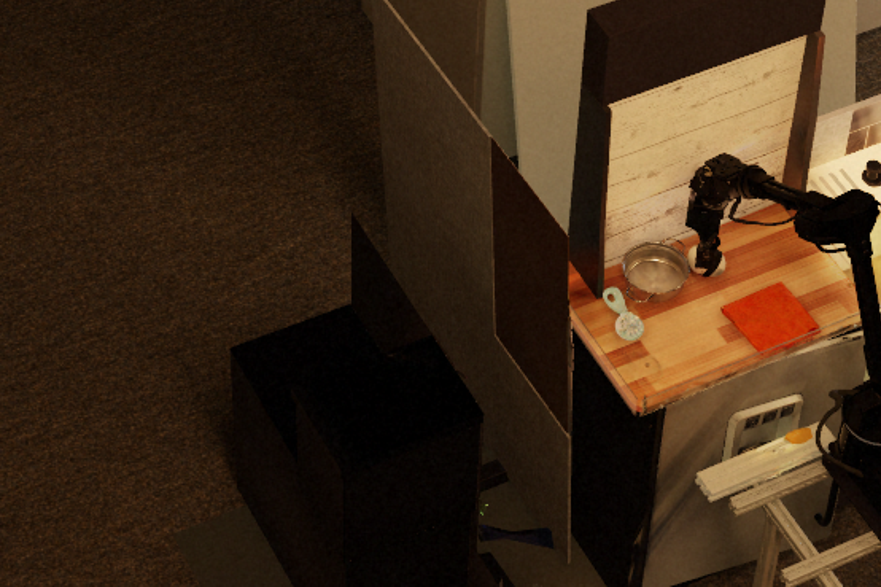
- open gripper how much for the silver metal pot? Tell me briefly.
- It measures about 0.09 m.
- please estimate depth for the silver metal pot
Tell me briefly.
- That's 3.78 m.
